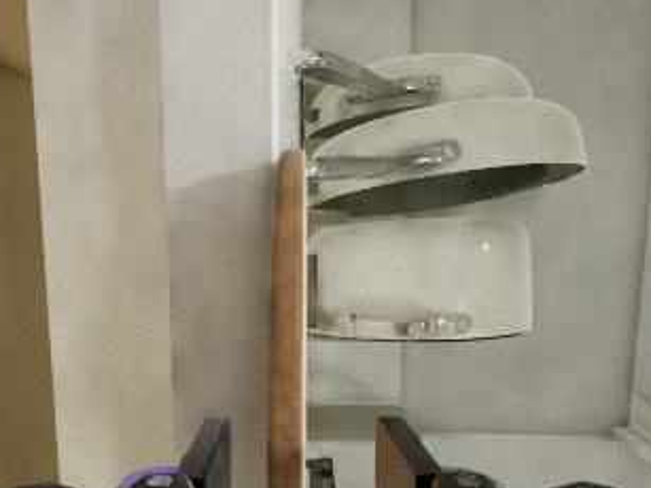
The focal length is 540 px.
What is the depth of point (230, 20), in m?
0.17
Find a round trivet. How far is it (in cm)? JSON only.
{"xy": [289, 262], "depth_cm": 13.6}
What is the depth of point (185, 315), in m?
0.18
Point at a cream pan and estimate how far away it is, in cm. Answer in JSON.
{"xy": [452, 143], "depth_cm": 47.6}
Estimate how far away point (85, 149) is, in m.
0.21
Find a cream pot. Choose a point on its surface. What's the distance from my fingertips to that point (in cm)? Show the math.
Where the fingertips would meet: pixel (302, 450), depth ≈ 14.6 cm
Cream pot: pixel (412, 262), depth ≈ 52.7 cm
Ahead = object depth − fingertip depth = 52.7 − 14.6 = 38.1 cm
Right of the fingertips ≈ 13.0 cm
Down from the fingertips ≈ -8.8 cm
Straight-line distance = √(ahead² + right² + down²) = √(38.1² + 13.0² + (-8.8)²) = 41.2 cm
